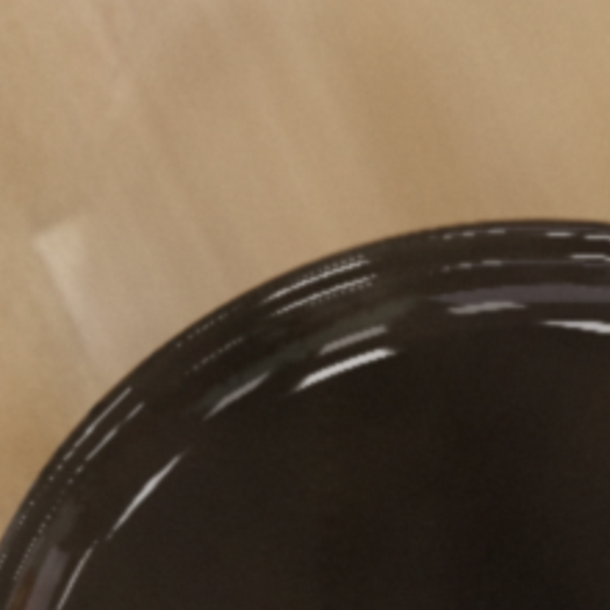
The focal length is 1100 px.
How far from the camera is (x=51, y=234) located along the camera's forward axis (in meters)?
0.190

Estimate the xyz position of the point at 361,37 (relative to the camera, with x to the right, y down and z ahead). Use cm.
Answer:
(0.9, -4.3, 17.5)

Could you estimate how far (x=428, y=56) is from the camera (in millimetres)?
174

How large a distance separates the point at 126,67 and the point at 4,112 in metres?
0.021

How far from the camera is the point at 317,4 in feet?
0.572

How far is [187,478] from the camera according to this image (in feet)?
0.354

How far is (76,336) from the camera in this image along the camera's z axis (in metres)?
0.194

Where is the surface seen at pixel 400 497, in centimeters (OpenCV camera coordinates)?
(0.9, 1.8, 10.4)

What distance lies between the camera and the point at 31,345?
195 millimetres

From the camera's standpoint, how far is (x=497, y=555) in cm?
10.4

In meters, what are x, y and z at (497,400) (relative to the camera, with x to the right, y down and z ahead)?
(0.018, 0.009, 0.102)

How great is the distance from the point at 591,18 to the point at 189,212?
0.239ft

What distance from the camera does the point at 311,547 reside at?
10.7 cm

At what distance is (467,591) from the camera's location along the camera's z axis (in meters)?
0.105
